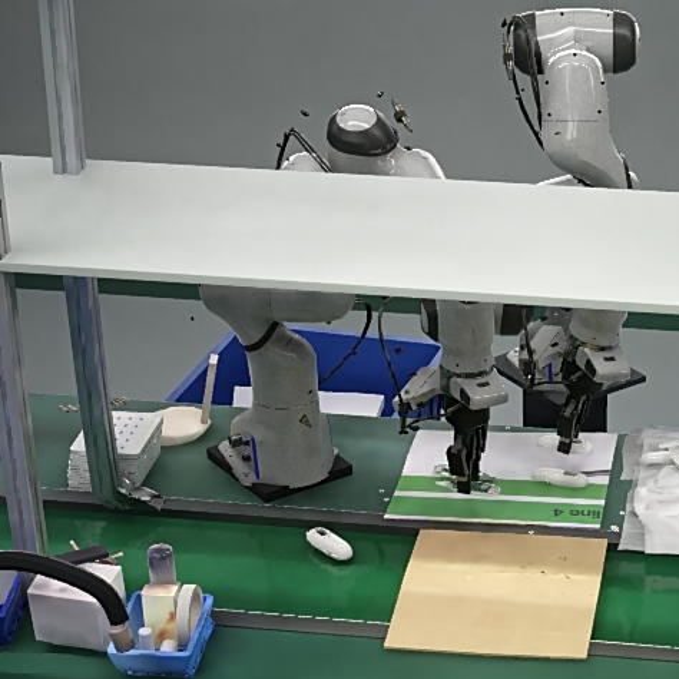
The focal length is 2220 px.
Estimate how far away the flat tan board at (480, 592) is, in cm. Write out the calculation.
Physical span ~ 30.7 cm
Endpoints: (401, 587), (597, 600)
Apparent span = sqrt((597 - 401)**2 + (600 - 587)**2) = 196 px
Depth = focal length * physical span / apparent span = 2220 * 30.7 / 196 = 347.7 cm
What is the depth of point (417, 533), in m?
3.633
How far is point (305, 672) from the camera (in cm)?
326.3
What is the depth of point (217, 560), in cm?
357.4
